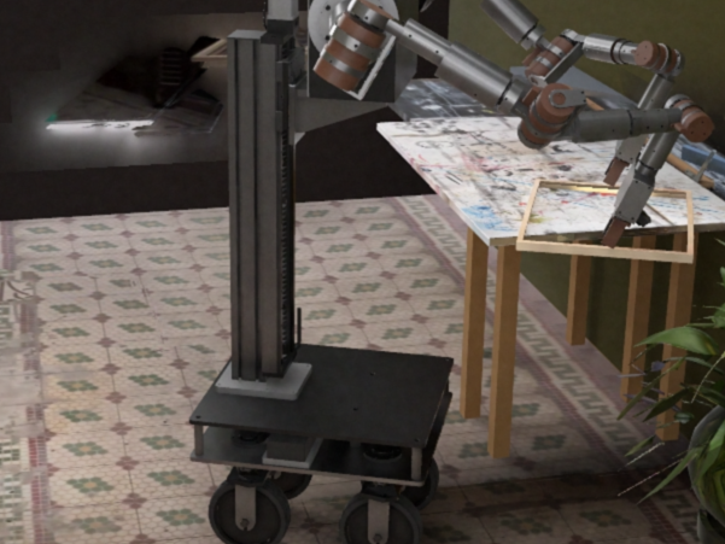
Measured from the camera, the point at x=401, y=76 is 3.15 m away.
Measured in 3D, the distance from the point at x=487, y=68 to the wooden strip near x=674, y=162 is 1.09 m.
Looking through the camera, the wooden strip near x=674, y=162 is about 3.68 m away.
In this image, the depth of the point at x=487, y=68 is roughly 2.73 m.
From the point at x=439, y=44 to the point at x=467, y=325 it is 1.53 m.
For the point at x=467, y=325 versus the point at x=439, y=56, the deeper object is the point at x=467, y=325.
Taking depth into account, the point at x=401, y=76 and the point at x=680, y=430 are 1.54 m apart.
